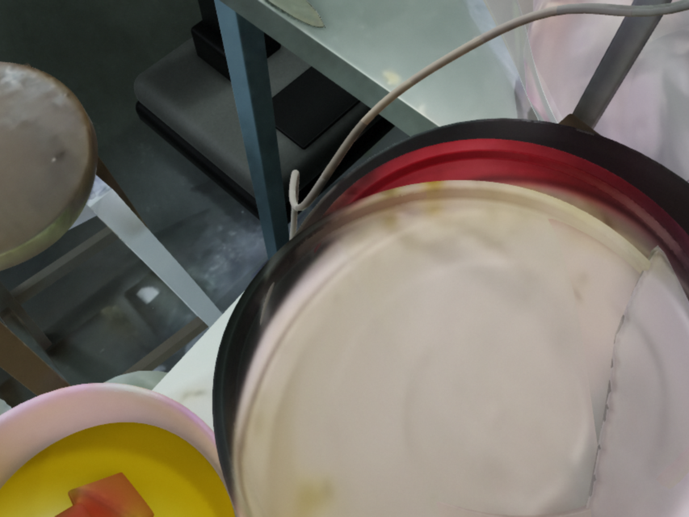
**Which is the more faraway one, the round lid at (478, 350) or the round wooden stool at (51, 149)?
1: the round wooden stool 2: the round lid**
1

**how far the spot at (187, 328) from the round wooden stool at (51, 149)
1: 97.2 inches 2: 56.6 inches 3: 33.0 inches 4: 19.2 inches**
4

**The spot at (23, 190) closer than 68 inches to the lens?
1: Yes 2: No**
1

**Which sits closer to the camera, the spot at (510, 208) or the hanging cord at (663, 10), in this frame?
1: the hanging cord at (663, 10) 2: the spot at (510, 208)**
1

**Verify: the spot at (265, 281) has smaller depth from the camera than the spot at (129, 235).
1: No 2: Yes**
2

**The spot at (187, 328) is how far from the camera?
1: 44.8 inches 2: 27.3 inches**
1

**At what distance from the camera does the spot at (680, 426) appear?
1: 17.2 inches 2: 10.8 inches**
2

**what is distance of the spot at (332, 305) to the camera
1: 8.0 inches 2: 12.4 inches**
2

